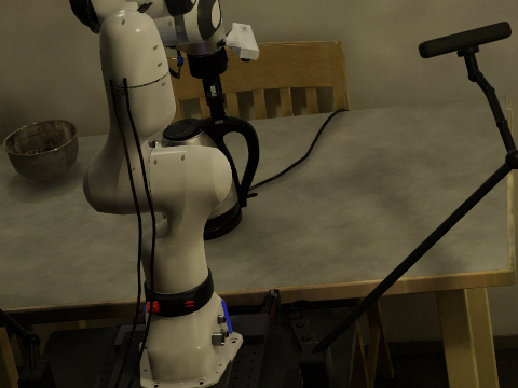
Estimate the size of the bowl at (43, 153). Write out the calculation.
Actual size ≈ 15.7 cm
Opposite edges: (6, 151), (78, 151)
Size in pixels = 78 − 6 = 72 px
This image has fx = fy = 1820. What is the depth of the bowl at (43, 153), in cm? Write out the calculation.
Distance = focal length × actual size / size in pixels = 1820 × 15.7 / 72 = 396.9 cm
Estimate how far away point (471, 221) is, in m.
3.539
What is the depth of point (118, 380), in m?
3.075
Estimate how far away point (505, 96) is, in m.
3.993
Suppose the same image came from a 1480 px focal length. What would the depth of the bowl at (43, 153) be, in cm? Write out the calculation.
Distance = focal length × actual size / size in pixels = 1480 × 15.7 / 72 = 322.7 cm
